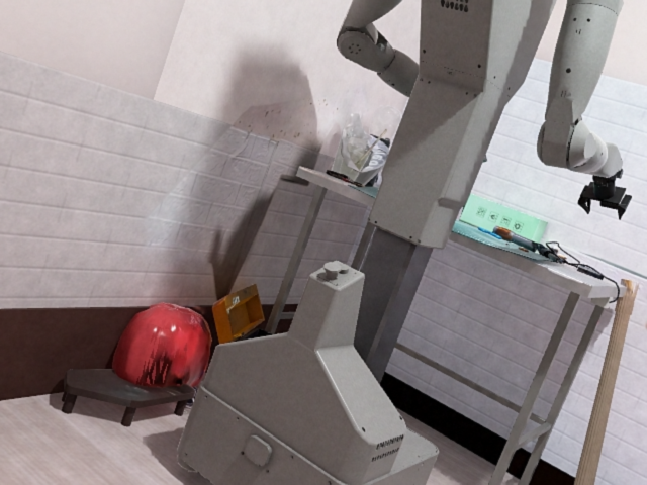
**distance from camera to the translucent container @ (359, 156) in meters?**
Maybe 2.50 m.

**how far between the green cutting mat @ (476, 236) and the red dome @ (167, 331)
Give it in meters.**
Around 0.93 m, point to point.

**Give me the range from the camera to the red dome @ (167, 331). Give it in meters.**
2.05 m.

**The translucent container @ (359, 156) and the spot at pixel (386, 433): distance in meters?**
About 1.16 m, straight-line.

